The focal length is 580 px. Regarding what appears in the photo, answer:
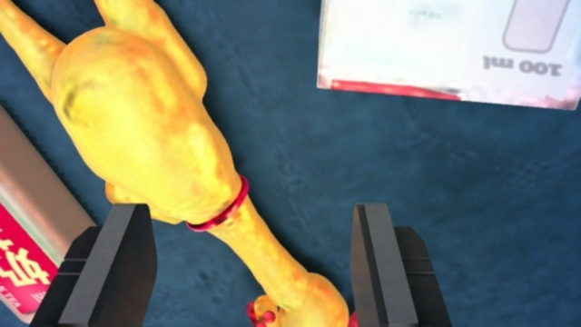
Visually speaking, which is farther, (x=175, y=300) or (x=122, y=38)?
(x=175, y=300)

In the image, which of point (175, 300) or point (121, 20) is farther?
point (175, 300)

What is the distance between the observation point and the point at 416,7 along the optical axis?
7.93 inches

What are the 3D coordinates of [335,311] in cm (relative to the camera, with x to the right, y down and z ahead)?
(2.8, 9.2, 35.9)

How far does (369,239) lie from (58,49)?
0.223 metres

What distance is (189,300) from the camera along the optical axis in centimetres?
39.8

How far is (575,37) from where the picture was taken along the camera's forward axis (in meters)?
0.207

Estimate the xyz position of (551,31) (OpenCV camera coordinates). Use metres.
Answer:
(0.093, -0.047, 0.206)

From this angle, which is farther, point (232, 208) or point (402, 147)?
point (402, 147)

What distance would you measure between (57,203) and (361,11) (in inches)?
8.43

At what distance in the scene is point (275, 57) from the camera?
303 mm

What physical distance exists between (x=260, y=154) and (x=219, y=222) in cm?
5.0

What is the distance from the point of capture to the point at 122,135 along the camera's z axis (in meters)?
0.257

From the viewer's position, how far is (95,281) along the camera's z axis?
0.105 m

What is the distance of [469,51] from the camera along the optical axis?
0.689 ft

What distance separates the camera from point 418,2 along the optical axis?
0.657 ft

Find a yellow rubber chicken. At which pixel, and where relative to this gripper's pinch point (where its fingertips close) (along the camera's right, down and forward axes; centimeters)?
(109,77), offset (-7.0, -5.6, 12.1)

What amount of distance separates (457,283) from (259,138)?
17.3 cm
